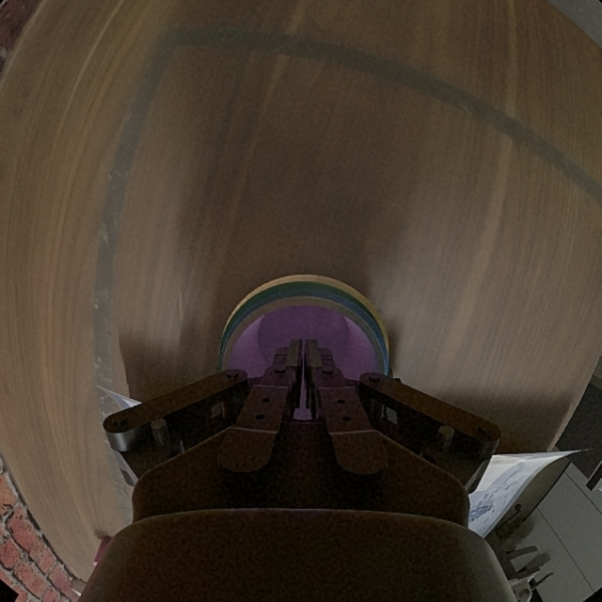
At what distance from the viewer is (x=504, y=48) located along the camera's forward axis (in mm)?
134

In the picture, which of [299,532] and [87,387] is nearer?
[299,532]

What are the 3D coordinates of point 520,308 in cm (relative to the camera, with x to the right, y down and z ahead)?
(17.3, 0.6, 18.4)

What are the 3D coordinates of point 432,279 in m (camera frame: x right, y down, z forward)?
(0.087, -0.014, 0.180)

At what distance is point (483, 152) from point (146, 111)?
0.785 feet

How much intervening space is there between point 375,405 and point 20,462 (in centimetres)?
51.5

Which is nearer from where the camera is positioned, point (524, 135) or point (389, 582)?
point (389, 582)

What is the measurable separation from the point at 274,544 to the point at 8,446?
0.520m

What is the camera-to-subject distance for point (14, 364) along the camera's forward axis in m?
0.202

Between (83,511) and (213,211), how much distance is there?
0.447m

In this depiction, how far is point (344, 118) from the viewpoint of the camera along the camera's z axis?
15.7cm

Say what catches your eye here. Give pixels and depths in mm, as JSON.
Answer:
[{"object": "blue cup", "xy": [331, 297], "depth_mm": 124}]

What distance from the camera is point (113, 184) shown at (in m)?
0.166

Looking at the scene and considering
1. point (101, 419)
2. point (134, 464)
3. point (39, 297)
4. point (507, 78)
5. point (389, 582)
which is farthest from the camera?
point (101, 419)

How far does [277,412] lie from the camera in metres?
0.079

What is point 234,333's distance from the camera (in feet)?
0.409

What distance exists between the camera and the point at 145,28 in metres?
0.135

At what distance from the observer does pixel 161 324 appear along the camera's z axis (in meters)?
0.188
